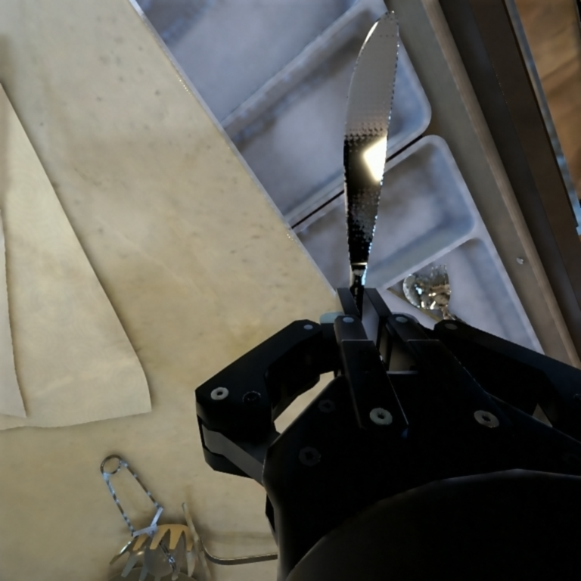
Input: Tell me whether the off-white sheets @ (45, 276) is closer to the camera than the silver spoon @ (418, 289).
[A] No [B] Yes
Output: B
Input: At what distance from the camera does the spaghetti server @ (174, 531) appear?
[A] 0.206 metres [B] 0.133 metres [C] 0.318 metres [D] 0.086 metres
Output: C
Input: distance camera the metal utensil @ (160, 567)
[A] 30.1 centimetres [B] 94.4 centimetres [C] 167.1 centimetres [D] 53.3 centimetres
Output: A
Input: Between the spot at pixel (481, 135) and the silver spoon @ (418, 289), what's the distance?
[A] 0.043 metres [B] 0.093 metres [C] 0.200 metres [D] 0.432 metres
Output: C
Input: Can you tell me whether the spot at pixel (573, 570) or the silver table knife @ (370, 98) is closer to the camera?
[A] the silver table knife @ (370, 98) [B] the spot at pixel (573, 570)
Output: B
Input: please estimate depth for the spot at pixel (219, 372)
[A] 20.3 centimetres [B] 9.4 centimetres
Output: B
